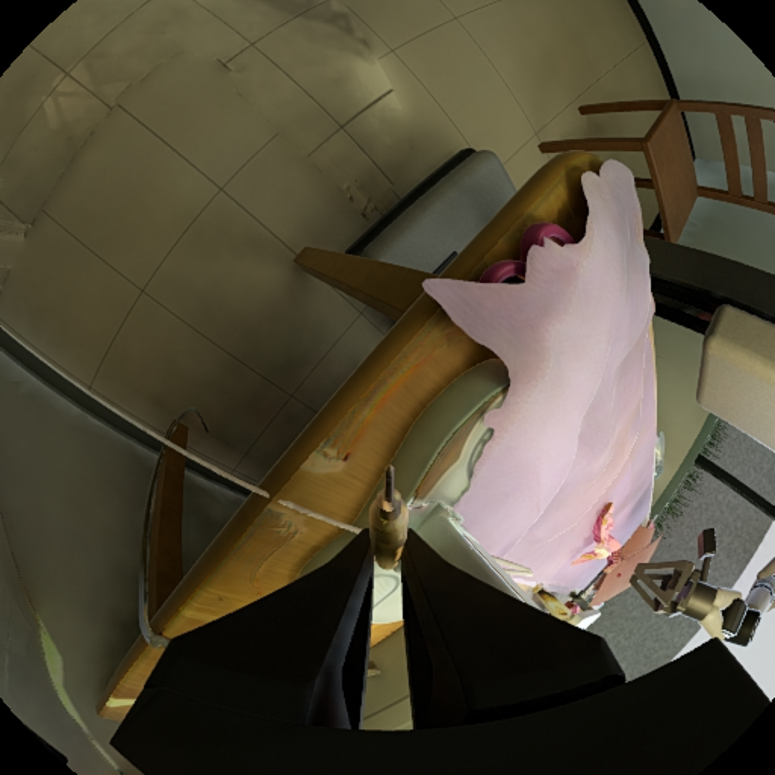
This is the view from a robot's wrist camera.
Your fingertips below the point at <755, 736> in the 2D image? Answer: Nope.
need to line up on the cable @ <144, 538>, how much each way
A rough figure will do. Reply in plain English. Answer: Needs 0.19 metres left and 0.09 metres down to point at the cable @ <144, 538>.
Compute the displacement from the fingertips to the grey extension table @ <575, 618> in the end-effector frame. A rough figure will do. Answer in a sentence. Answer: Shift 0.24 metres right, 0.29 metres down and 0.17 metres forward.
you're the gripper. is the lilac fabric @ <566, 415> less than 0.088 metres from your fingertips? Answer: Nope.
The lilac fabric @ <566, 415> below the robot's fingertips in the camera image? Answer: Nope.
